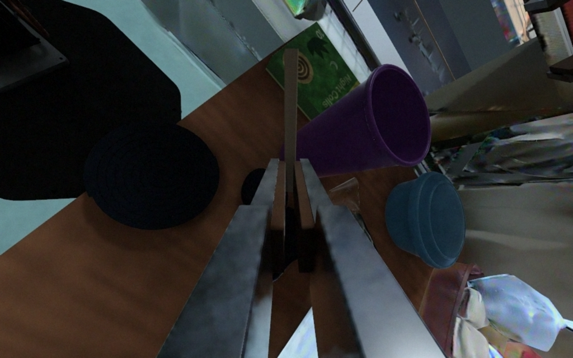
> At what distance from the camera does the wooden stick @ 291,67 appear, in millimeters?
63mm from the camera.
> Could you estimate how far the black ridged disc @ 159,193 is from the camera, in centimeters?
The depth is 18.5cm.
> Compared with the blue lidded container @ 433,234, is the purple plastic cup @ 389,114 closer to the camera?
Yes
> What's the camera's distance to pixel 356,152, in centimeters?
15.5cm from the camera.
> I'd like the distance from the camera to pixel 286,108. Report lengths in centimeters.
Roughly 6.8cm.
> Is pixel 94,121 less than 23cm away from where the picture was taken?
No
